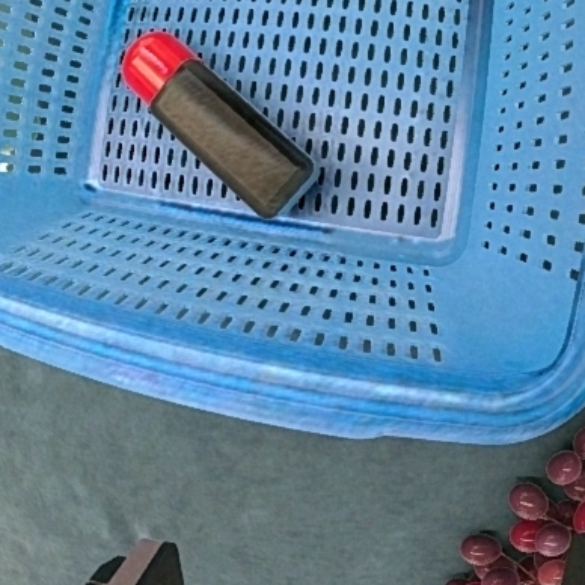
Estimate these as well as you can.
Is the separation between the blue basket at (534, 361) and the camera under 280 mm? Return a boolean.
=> True
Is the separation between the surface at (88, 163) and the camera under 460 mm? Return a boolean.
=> True
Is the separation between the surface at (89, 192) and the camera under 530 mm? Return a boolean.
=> True
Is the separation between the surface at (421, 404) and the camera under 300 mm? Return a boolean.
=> True
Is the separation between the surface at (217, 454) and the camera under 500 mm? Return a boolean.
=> True
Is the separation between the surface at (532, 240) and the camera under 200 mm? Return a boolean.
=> True
